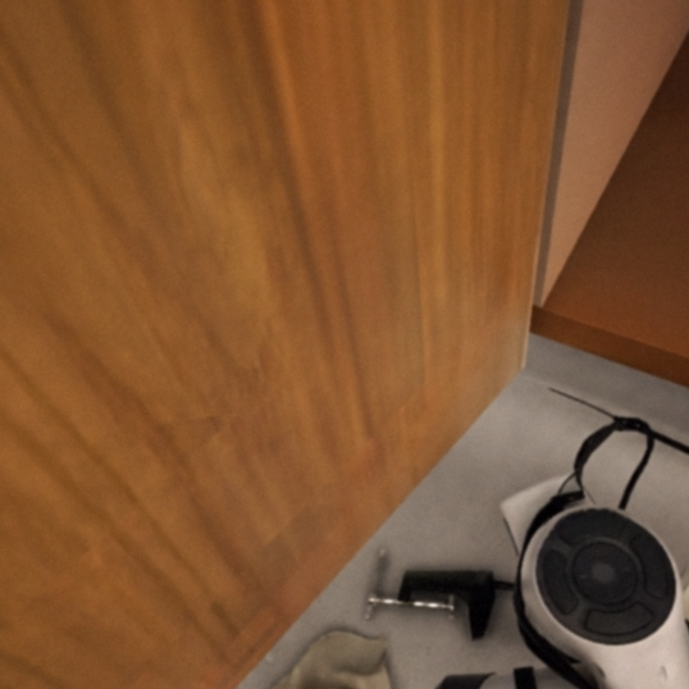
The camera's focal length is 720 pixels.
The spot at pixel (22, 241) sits 94 millimeters from the camera.
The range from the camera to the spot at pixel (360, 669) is 688 millimeters.
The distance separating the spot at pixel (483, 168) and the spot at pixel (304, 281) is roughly 63 millimeters.
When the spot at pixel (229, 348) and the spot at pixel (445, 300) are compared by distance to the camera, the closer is the spot at pixel (229, 348).
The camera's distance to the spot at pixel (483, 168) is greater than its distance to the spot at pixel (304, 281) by 33 millimeters.
